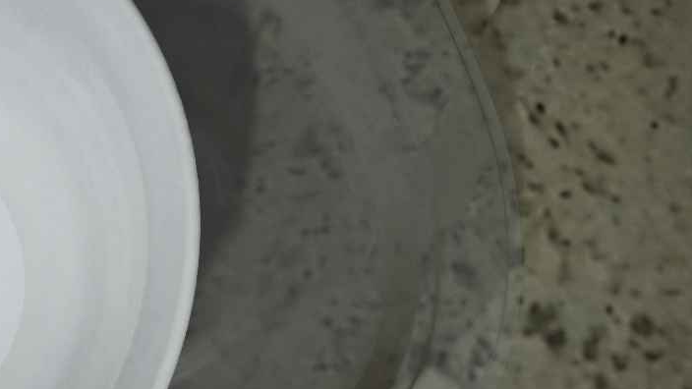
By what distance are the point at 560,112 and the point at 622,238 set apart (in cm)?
3.0

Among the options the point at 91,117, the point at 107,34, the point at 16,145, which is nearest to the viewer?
the point at 107,34

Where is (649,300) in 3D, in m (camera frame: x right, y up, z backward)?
(0.063, -0.022, -0.341)

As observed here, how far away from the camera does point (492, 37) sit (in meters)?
0.354

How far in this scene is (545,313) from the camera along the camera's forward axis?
34.1cm

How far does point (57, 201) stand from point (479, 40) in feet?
0.314

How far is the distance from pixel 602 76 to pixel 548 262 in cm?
4.2

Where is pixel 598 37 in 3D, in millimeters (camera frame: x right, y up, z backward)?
(54, 33, -354)

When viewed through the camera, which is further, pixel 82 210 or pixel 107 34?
pixel 82 210

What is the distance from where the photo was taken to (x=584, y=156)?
348 millimetres

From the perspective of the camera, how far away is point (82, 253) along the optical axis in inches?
12.90

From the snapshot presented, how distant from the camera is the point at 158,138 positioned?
283mm

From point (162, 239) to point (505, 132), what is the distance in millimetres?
97

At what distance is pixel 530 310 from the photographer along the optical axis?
13.43 inches

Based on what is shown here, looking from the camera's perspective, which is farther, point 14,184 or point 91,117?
point 14,184

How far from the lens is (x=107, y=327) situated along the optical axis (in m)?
0.310

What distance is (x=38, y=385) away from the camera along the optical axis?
324 millimetres

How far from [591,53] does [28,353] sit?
0.437ft

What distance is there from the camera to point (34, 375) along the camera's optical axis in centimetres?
32.6

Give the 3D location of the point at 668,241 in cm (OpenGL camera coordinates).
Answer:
(6.7, -1.0, -34.4)

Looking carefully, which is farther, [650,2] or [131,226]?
[650,2]

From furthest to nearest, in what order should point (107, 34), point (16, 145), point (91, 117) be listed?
point (16, 145)
point (91, 117)
point (107, 34)

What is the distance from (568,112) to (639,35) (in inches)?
0.91
